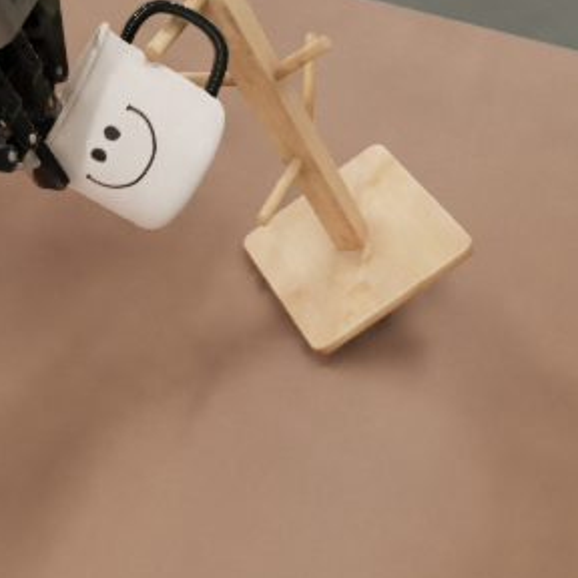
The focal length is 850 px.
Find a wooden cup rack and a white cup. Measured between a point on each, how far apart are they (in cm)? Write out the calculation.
Wooden cup rack: at (362, 269), depth ≈ 73.6 cm
White cup: at (115, 155), depth ≈ 47.4 cm
Difference in the image plane ≈ 19.6 cm
Depth difference = 73.6 - 47.4 = 26.2 cm
Total distance = sqrt(difference in the image plane^2 + depth difference^2) = sqrt(19.6^2 + 26.2^2) = 32.7 cm
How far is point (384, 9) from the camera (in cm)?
128.1
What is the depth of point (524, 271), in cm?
84.6
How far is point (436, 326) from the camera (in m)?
0.775
